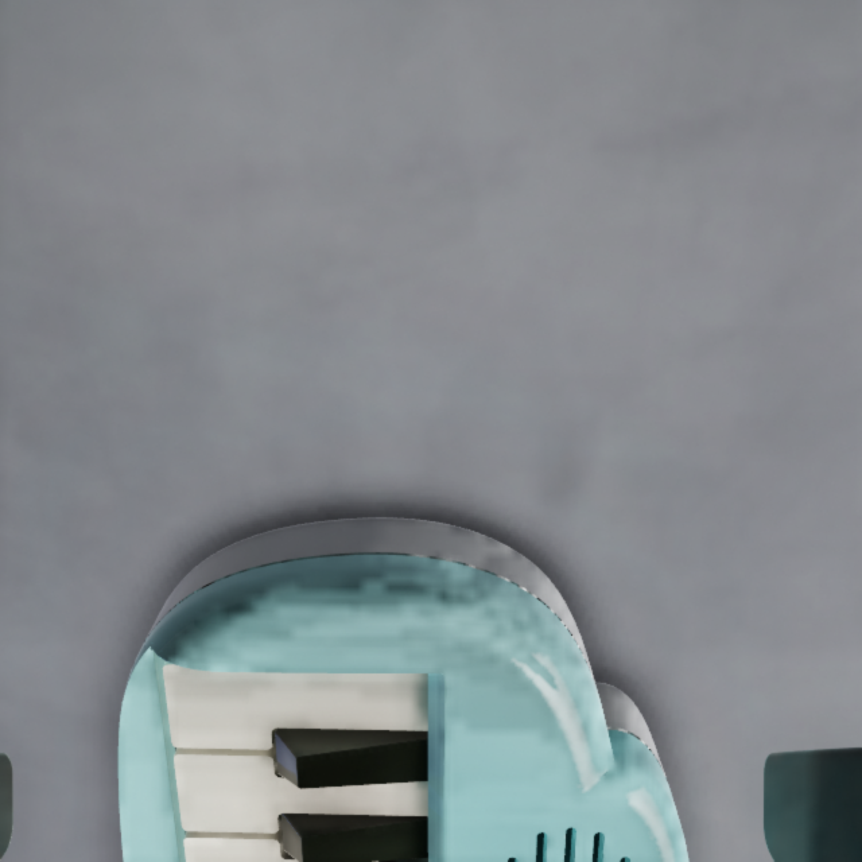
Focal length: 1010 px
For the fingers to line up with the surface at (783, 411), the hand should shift 55 mm to the right.
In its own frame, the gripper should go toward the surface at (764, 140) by 47 mm to the right and 78 mm up.
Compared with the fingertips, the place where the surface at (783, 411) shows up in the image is higher.
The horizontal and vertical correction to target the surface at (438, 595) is 6 mm to the right and 20 mm up.
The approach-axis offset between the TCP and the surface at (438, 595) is 12 mm.
